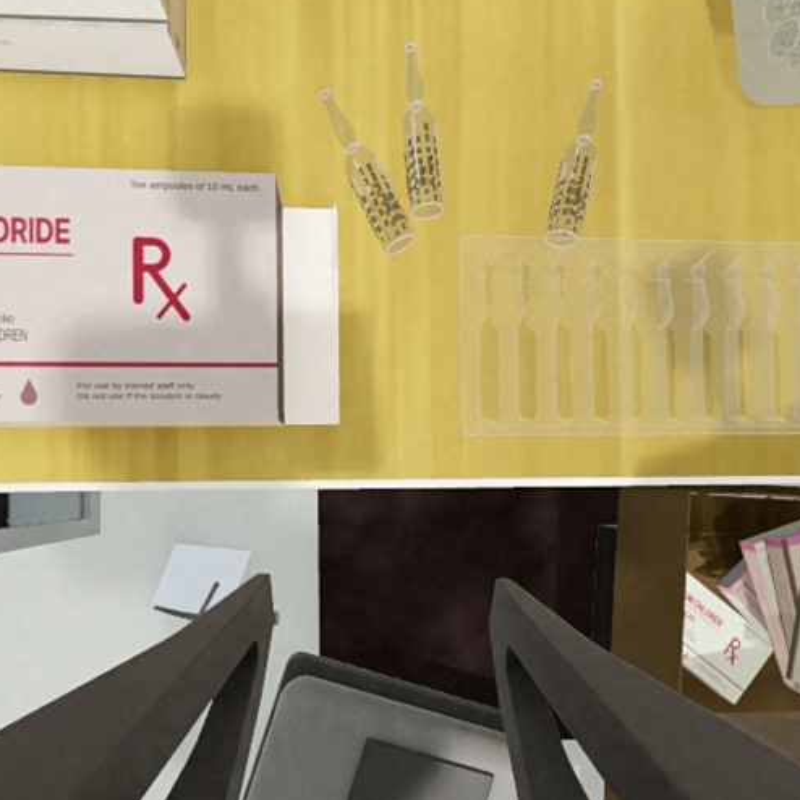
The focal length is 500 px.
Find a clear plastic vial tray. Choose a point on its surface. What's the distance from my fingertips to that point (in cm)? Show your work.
Where the fingertips would meet: at (382, 598), depth: about 11.4 cm
Clear plastic vial tray: at (760, 336), depth: about 25.0 cm
Ahead = object depth - fingertip depth = 25.0 - 11.4 = 13.6 cm
Right of the fingertips: about 19.0 cm
Down from the fingertips: about -9.7 cm
Total distance = sqrt(ahead^2 + right^2 + down^2) = sqrt(13.6^2 + 19.0^2 + (-9.7)^2) = 25.3 cm
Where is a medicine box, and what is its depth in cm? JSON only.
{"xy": [784, 546], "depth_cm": 66.1}
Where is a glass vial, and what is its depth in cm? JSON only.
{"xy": [567, 204], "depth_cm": 24.1}
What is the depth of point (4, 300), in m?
0.211
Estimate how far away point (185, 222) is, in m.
0.216
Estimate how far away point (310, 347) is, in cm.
24.5
